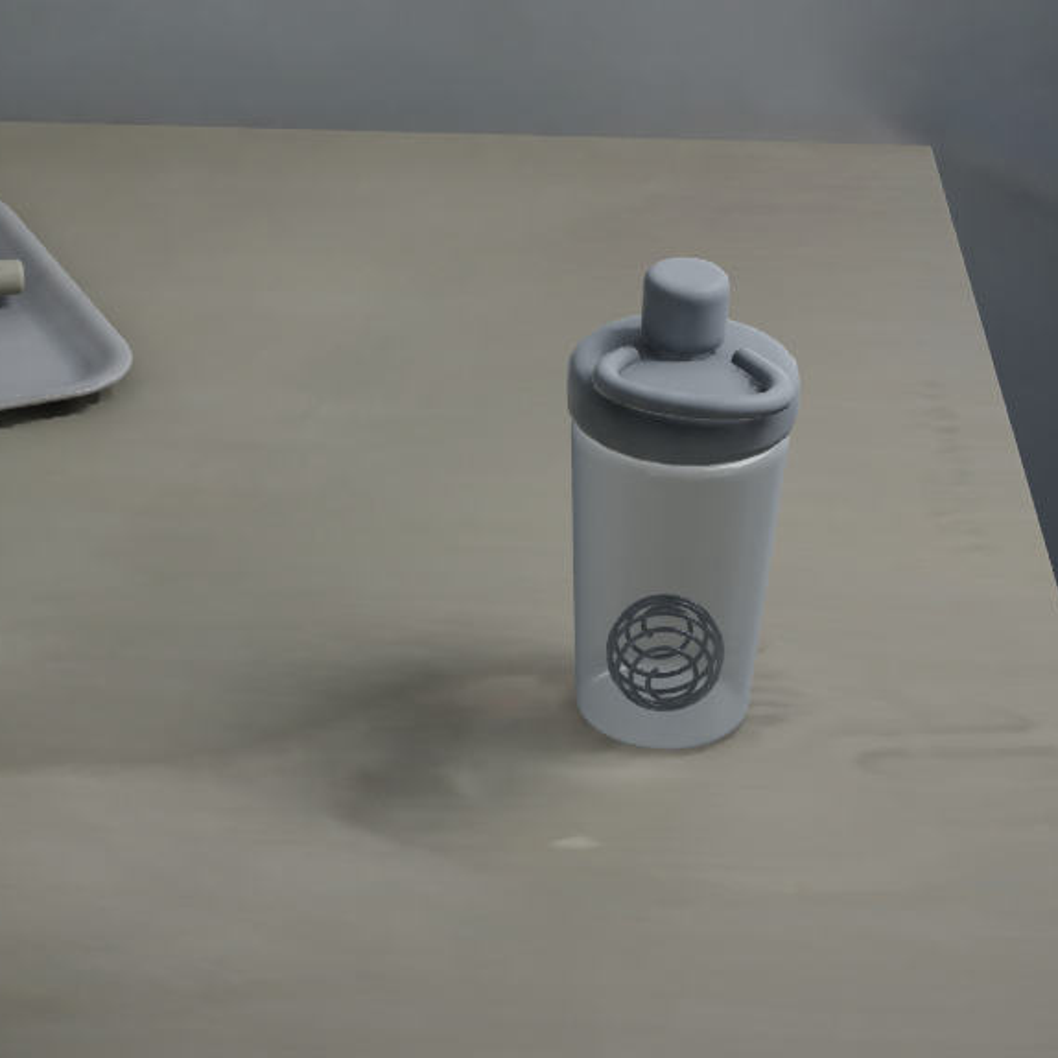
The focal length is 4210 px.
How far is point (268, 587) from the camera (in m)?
1.49
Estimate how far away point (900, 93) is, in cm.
184.1
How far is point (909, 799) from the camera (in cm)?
138.2
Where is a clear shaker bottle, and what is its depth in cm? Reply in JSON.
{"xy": [673, 673], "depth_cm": 138.2}
